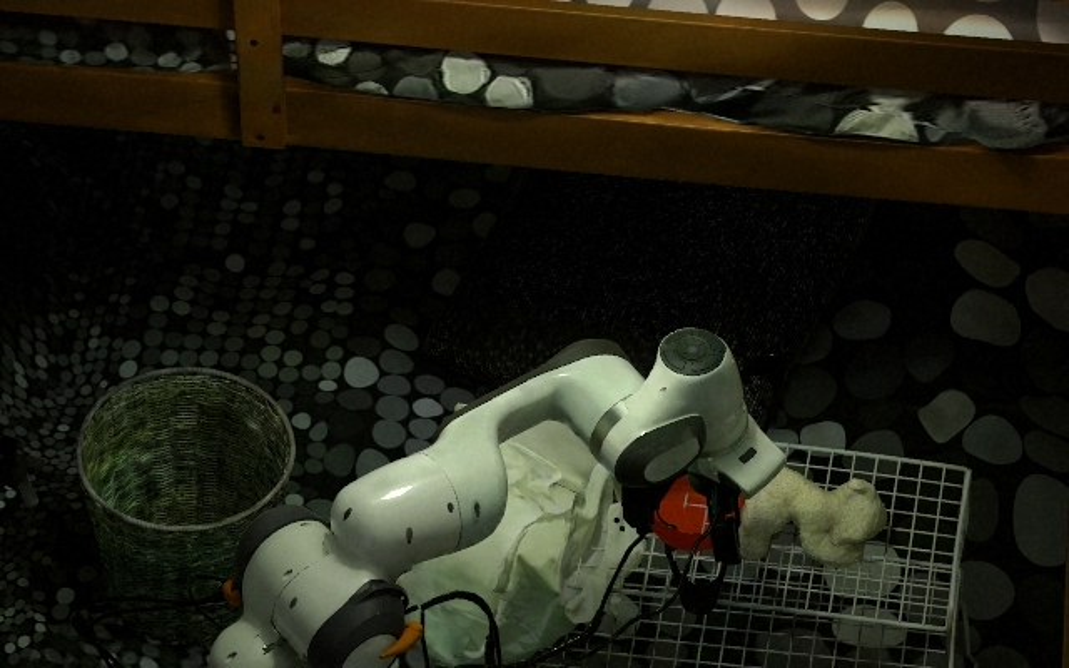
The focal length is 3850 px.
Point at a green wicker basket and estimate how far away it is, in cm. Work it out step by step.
Position in the image: (119, 521)
Edges: (87, 505), (295, 454)
Apparent size = sqrt((295 - 87)**2 + (505 - 454)**2) = 214 px
Actual size ~ 26.1 cm
Depth = focal length * actual size / apparent size = 3850 * 26.1 / 214 = 469.6 cm
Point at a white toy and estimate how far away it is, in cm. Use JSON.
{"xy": [835, 545], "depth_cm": 443.4}
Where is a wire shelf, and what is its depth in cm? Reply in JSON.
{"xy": [962, 530], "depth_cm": 450.0}
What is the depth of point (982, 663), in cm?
483.6
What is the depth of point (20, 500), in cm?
499.9
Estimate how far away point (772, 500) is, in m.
4.439
